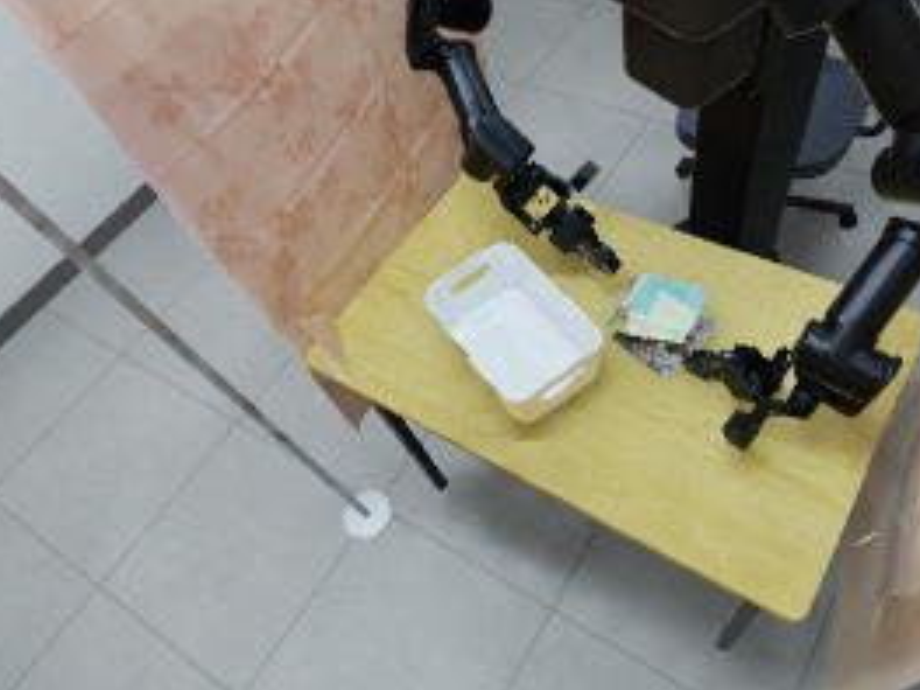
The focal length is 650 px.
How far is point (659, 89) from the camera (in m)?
1.06
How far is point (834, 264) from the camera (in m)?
2.11
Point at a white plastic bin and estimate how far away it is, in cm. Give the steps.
Location: (494, 330)
Opposite edges: (454, 269), (576, 391)
Size in pixels = sqrt((576 - 454)^2 + (391 - 269)^2) = 173 px
Actual size: about 32.3 cm
Distance from the camera = focal length * actual size / size in pixels = 650 * 32.3 / 173 = 121.4 cm
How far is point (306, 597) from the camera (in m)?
1.82
